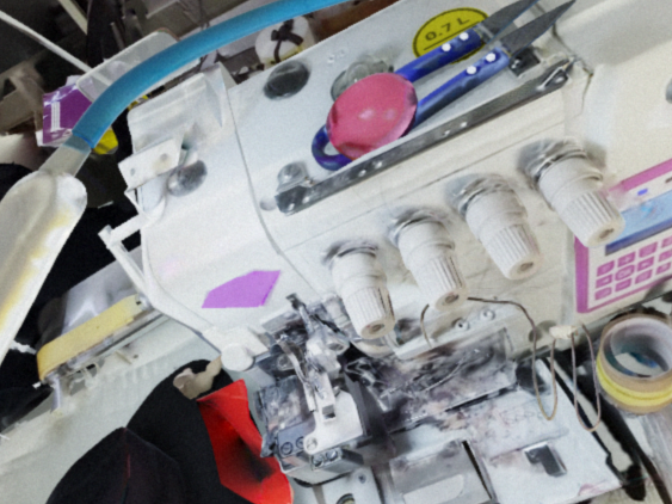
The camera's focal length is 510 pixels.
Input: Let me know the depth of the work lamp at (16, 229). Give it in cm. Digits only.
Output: 15.4
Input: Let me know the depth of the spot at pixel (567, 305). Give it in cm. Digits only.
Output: 31.9
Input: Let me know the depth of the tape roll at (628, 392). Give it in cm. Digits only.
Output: 31.8
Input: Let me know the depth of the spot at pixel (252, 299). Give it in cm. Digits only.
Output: 24.9
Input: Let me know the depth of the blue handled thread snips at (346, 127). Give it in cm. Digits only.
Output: 21.1
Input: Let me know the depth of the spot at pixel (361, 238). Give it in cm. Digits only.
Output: 23.2
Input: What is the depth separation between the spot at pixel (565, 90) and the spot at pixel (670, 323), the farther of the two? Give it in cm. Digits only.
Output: 8.9
